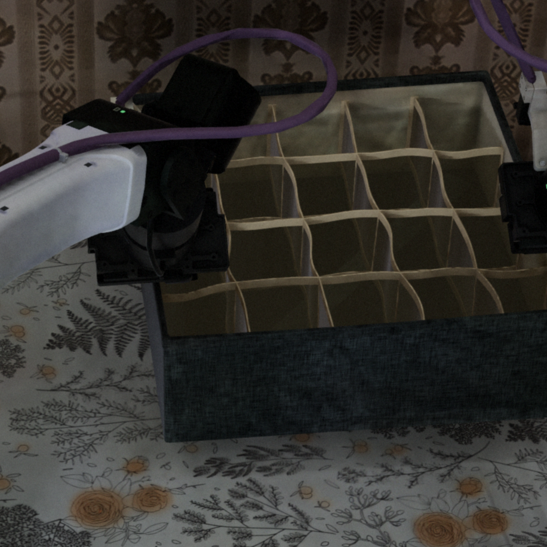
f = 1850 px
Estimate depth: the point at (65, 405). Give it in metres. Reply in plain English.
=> The distance from the camera to the point at (65, 405) comes out to 1.50 meters.
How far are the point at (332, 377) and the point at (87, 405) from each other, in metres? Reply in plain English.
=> A string stretched from the point at (332, 377) to the point at (87, 405) would measure 0.23 meters.
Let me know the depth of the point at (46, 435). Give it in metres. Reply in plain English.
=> The point at (46, 435) sits 1.47 meters from the camera.
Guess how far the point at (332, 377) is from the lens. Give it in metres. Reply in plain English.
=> By my estimate, the point at (332, 377) is 1.39 meters from the camera.
